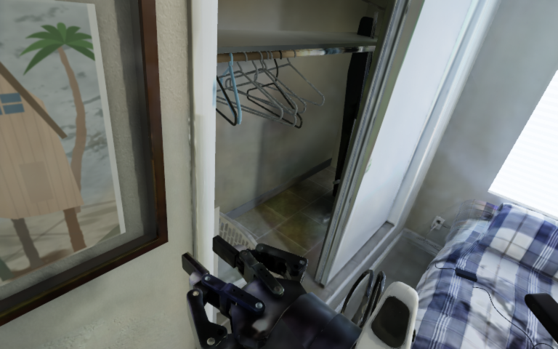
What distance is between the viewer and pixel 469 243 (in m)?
1.730

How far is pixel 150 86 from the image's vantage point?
35.4cm

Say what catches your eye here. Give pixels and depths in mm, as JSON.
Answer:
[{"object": "pillow", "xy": [519, 237], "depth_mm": 1593}, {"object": "white sliding closet door", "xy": [370, 179], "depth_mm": 1558}, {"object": "laundry basket", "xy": [229, 221], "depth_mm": 1787}]

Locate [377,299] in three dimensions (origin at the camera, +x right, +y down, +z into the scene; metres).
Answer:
(0.097, 0.122, 0.295)

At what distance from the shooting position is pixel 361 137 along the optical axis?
130.8cm

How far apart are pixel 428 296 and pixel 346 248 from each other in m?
0.500

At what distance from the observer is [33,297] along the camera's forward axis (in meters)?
0.360

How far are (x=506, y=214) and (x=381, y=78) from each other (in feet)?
3.906

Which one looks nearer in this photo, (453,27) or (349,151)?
(349,151)

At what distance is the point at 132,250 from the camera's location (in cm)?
44.4

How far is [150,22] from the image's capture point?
0.324 m

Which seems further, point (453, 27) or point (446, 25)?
point (453, 27)

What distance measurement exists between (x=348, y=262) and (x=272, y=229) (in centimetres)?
56.0

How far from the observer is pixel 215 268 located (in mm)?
1126

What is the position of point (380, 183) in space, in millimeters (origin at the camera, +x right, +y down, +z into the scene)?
(592, 53, 1756)

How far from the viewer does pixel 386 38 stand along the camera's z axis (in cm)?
111.4

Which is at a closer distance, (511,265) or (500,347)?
(500,347)

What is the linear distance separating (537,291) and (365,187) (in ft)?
3.215
